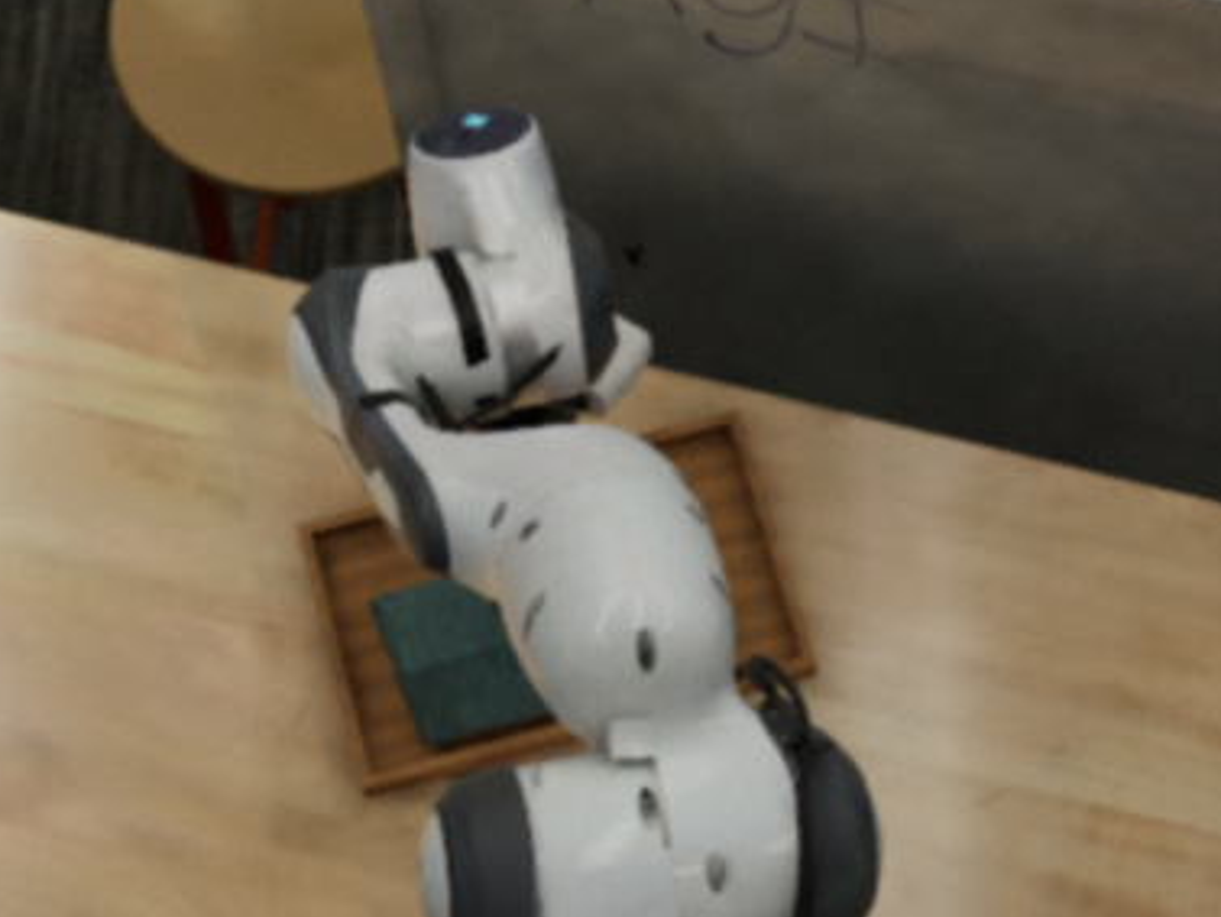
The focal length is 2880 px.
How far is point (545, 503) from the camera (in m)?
1.39
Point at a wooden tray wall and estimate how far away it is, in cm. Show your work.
Pixel: (756, 497)
Endpoints: (734, 421), (813, 676)
Size in pixels = sqrt((813 - 734)^2 + (676 - 421)^2) = 267 px
Real size: about 18.6 cm
Depth = focal length * real size / size in pixels = 2880 * 18.6 / 267 = 200.6 cm
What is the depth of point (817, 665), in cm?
193.5
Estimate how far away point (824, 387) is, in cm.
235.3
